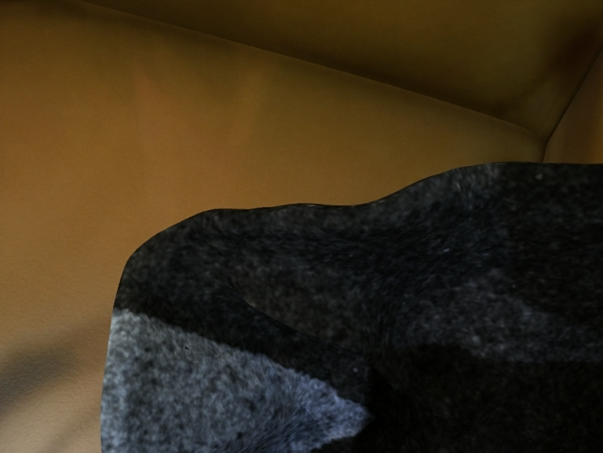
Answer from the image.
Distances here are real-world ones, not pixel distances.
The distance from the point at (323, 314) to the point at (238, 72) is 19.2 inches.
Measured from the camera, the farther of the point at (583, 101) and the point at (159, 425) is the point at (583, 101).
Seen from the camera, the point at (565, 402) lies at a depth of 4.9 inches.
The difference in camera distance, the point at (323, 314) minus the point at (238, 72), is -18.1 inches.
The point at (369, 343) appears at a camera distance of 4.5 inches.
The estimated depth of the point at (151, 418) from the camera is 4.3 inches.
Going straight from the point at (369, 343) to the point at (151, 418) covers 1.6 inches.
